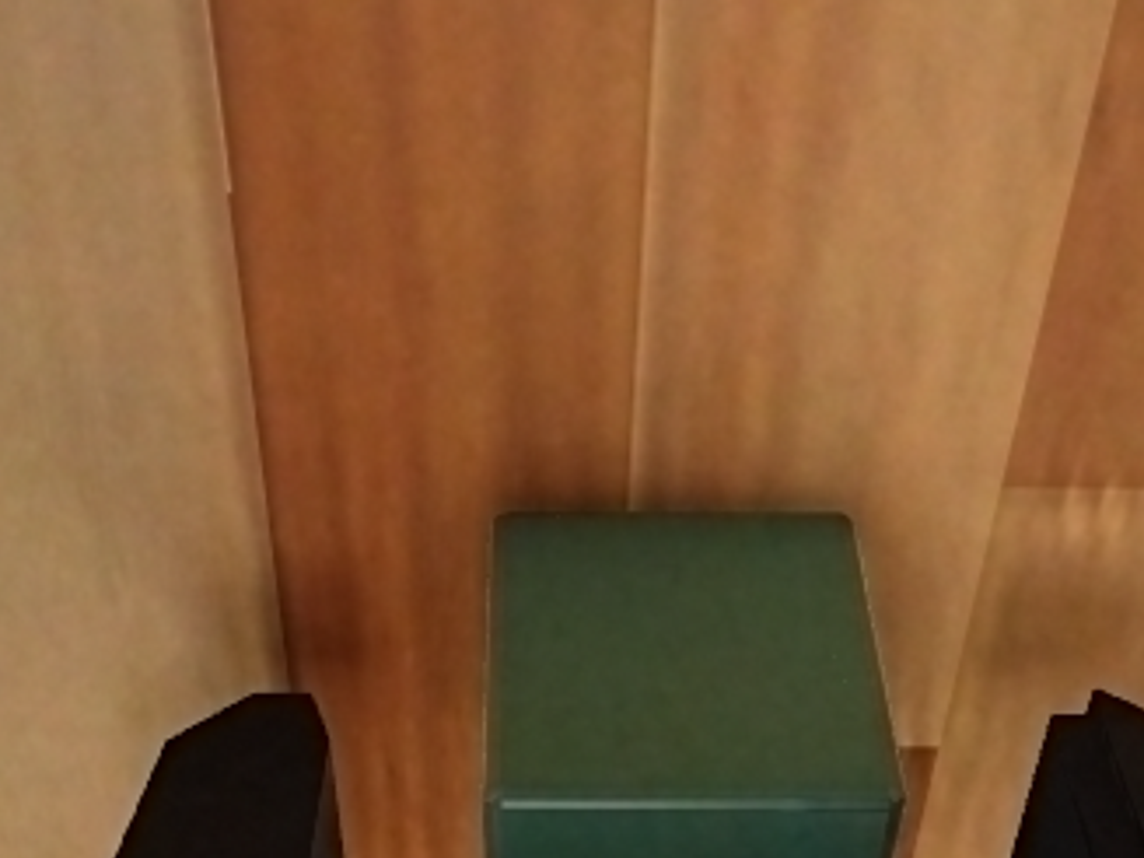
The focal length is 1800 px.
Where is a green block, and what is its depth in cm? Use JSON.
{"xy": [739, 831], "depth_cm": 12.5}
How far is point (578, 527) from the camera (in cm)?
14.3
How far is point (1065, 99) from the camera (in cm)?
12.1
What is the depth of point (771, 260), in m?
0.129
